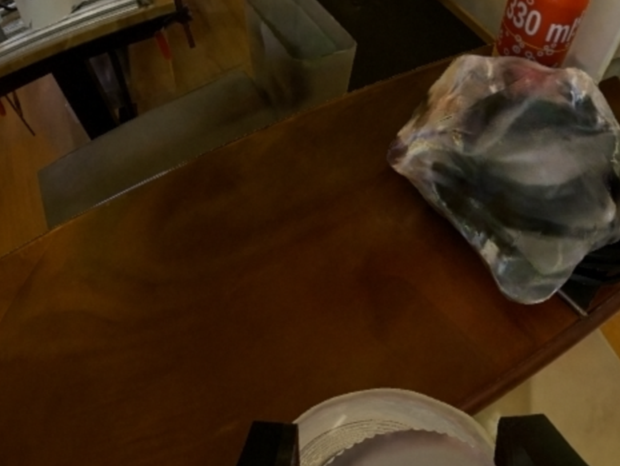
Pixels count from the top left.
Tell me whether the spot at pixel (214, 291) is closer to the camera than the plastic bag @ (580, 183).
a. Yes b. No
b.

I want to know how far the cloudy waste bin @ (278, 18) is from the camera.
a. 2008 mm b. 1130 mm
b.

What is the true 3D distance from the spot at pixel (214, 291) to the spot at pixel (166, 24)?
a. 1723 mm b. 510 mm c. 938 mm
c.

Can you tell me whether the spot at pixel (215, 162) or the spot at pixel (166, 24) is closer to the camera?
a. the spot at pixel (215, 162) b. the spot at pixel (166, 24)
a.

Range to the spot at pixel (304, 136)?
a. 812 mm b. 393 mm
b.

